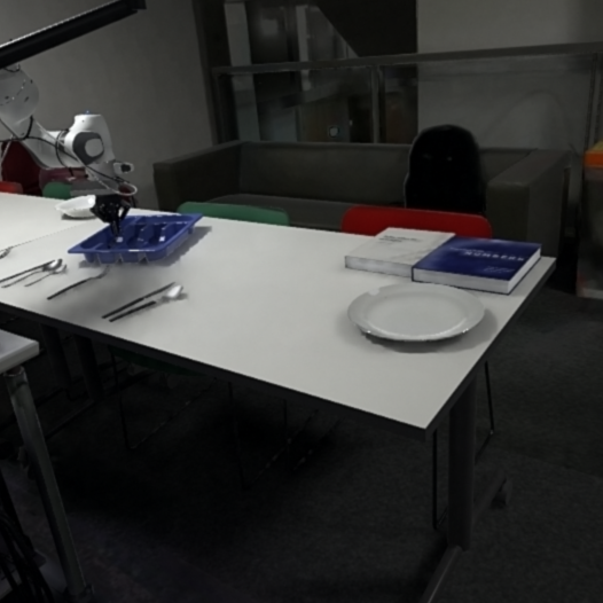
Question: Say which is nearer to the lens: the blue cutlery tray at [157, 230] or the white plate at [436, 307].
[1] the white plate [2] the blue cutlery tray
Answer: 1

Question: Say which is nearer to the lens: the blue book at [485, 259] or the surface at [425, 435].
[1] the surface at [425, 435] [2] the blue book at [485, 259]
Answer: 1

Question: Say which is nearer to the lens: the white book at [398, 250] or the surface at [23, 551].
[1] the surface at [23, 551] [2] the white book at [398, 250]
Answer: 1

Question: Say which is nearer to the lens: the surface at [470, 452] or the surface at [483, 506].
[1] the surface at [470, 452] [2] the surface at [483, 506]
Answer: 1

Question: Say which is nearer to the lens: the surface at [183, 328] or the surface at [83, 266].
[1] the surface at [183, 328] [2] the surface at [83, 266]
Answer: 1

Question: I'd like the distance from the camera to the surface at [26, 99].
[1] 0.42 meters [2] 0.23 meters [3] 1.39 meters [4] 0.77 meters
Answer: 3

Question: how far away is the surface at [483, 506] from the blue cutlery tray at [157, 230]
[1] 7.93 meters [2] 1.20 meters [3] 2.25 meters [4] 4.22 meters
Answer: 2

